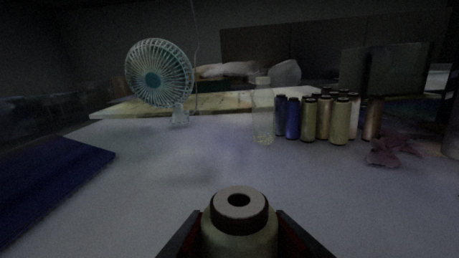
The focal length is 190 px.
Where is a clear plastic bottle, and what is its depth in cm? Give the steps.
Position in the image: (264, 133)
Edge pixels: (263, 84), (263, 145)
Size in the image = 145 - 84 = 61 px
Actual size ≈ 16.7 cm
Distance = focal length × actual size / size in the image = 190 × 16.7 / 61 = 52.0 cm
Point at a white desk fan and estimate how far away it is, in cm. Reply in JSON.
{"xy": [158, 73], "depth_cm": 58.6}
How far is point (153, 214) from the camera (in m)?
0.312
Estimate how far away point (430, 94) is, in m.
0.874
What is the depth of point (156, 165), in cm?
47.1
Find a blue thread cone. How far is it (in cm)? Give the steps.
Position in the image: (294, 125)
Edge pixels: (291, 140), (293, 97)
Size in the image = √((293 - 291)² + (140 - 97)²) = 43 px
Actual size ≈ 12.4 cm
Distance = focal length × actual size / size in the image = 190 × 12.4 / 43 = 54.8 cm
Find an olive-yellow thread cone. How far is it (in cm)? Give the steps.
Position in the image: (344, 110)
Edge pixels: (337, 146), (342, 97)
Size in the image = √((342 - 337)² + (146 - 97)²) = 49 px
Actual size ≈ 12.7 cm
Distance = focal length × actual size / size in the image = 190 × 12.7 / 49 = 49.2 cm
